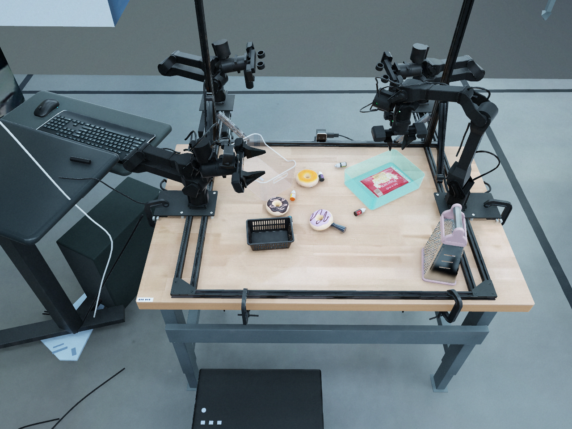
Operator: What's nearer the camera in this picture, the box grater at <456, 241> or the black basket at <263, 240>?
Robot: the box grater
Operator: What's the camera's distance to the orange-topped donut at <305, 174>?
Robot: 1.75 m
Operator: Need depth of the popcorn packet at <385, 181> from the camera.
Robot: 1.74 m
Operator: Let me know the depth of the lilac donut at <323, 225>.
Robot: 1.56 m
Operator: Which is nearer to the camera, would you say: the chocolate donut at <283, 210> or the surface at <241, 174>?
Robot: the surface at <241, 174>
Operator: ok so the surface at <252, 77> and the surface at <285, 134>, which one is further away from the camera in this shot
Robot: the surface at <285, 134>
